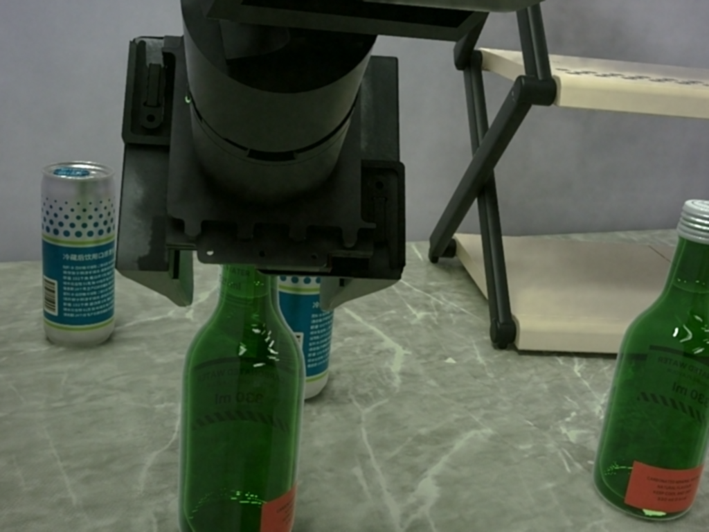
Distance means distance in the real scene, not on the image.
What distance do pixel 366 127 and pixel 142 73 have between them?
0.10 m

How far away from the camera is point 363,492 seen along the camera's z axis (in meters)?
0.51

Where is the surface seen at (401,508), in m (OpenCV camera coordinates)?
(0.027, 0.141, 0.497)

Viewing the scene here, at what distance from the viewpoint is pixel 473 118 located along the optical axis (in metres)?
0.82

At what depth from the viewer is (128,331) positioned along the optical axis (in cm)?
68.7

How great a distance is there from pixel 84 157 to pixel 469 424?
0.45 meters

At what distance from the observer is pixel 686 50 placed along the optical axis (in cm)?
108.1

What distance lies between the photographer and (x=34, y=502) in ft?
1.53

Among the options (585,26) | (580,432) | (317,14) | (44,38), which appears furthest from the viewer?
(585,26)

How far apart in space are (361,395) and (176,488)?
0.17 m

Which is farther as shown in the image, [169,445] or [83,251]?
[83,251]

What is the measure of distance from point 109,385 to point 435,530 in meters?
0.26

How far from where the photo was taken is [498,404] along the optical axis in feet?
2.08

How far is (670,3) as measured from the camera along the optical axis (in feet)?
3.43

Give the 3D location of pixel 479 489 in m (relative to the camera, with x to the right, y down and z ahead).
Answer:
(0.077, 0.137, 0.523)

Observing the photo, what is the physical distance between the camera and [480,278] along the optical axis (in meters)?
0.83

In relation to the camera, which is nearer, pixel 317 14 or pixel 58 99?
pixel 317 14

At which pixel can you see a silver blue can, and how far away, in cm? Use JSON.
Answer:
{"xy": [87, 322], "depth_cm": 64.3}
